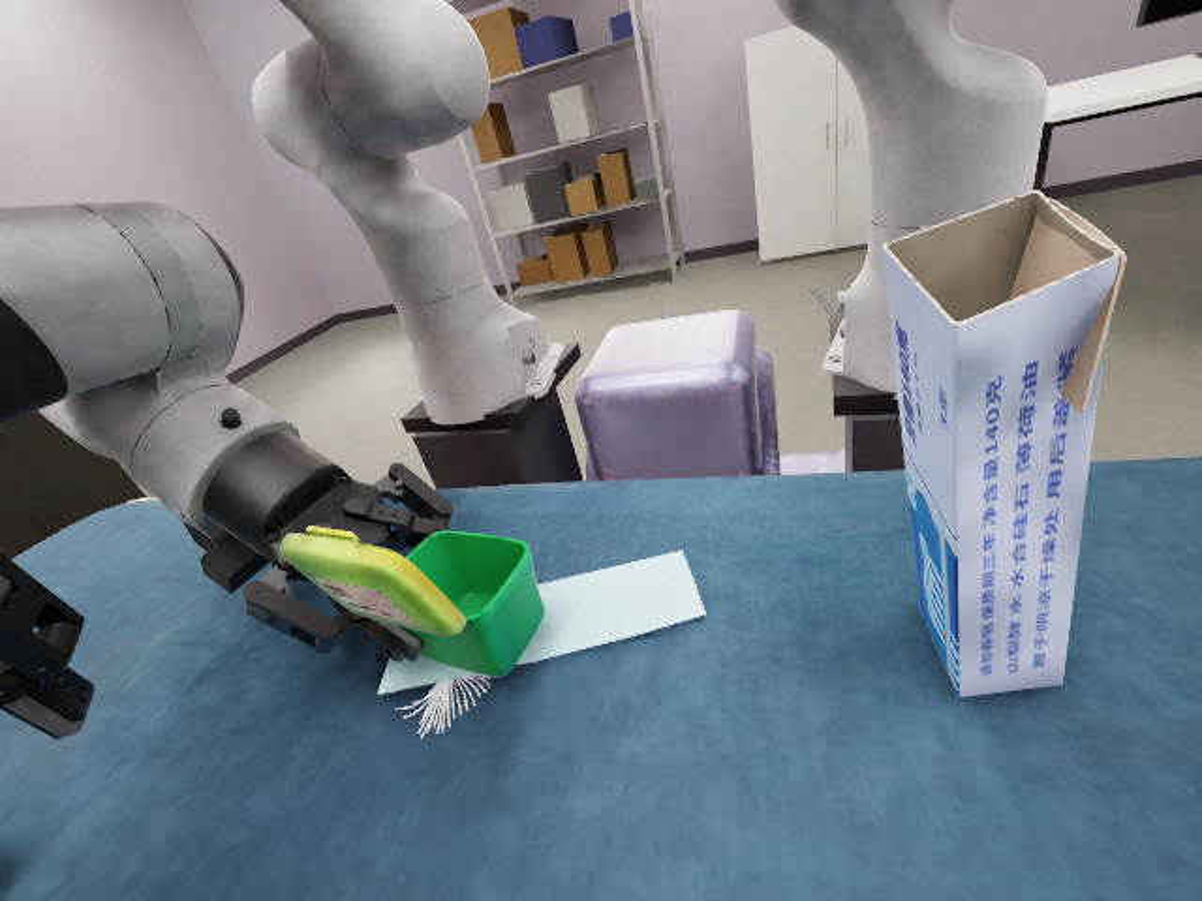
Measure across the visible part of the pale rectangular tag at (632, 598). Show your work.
Actual span ≈ 10.6 cm
Endpoints: (541, 622), (694, 582)
Apparent span = √((694 - 541)² + (622 - 582)²) = 158 px
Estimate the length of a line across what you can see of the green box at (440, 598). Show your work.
Actual span ≈ 14.0 cm
Endpoints: (311, 580), (544, 613)
Apparent span = √((544 - 311)² + (613 - 580)²) = 235 px
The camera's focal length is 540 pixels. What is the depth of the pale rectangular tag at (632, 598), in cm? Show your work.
Distance from the camera = focal length · actual span / apparent span = 540 · 10.6 / 158 = 36.2 cm
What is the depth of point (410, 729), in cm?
31.8
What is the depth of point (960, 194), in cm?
38.5
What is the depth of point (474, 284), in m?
0.595
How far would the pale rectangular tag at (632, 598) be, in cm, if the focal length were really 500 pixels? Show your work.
Distance from the camera = focal length · actual span / apparent span = 500 · 10.6 / 158 = 33.5 cm
